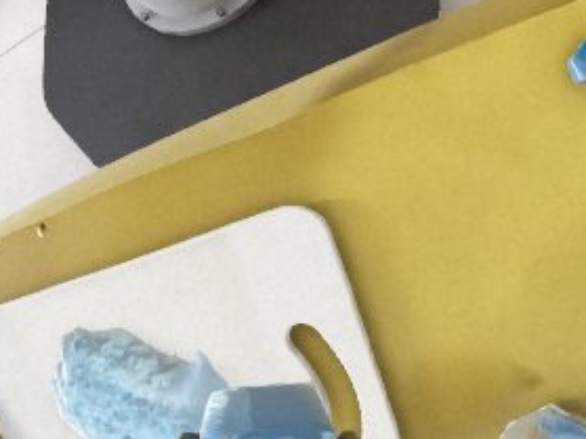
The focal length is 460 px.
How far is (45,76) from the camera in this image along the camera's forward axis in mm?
534

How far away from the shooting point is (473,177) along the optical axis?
203 millimetres

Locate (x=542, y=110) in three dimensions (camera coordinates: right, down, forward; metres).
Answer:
(0.119, -0.048, 0.192)

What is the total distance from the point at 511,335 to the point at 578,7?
6.41 inches

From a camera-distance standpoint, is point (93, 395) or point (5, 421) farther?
point (5, 421)

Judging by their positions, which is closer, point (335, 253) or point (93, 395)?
point (335, 253)

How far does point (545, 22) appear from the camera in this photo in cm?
18.8

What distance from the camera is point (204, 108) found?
464mm

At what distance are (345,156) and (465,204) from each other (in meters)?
0.06

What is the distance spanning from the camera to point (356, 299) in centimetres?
22.1

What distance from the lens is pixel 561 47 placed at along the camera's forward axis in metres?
0.19

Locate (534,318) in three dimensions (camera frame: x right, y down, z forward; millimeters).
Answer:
(114, 50, 196)

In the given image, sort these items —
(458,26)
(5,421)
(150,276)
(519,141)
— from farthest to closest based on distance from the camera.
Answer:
(5,421) > (150,276) > (458,26) > (519,141)

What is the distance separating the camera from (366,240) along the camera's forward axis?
219 millimetres

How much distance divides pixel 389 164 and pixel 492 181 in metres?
0.05

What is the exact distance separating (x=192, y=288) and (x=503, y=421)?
17.5cm

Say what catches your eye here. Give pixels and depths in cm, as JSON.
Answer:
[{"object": "white cutting board", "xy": [240, 314], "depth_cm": 23.0}]

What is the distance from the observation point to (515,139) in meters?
0.20
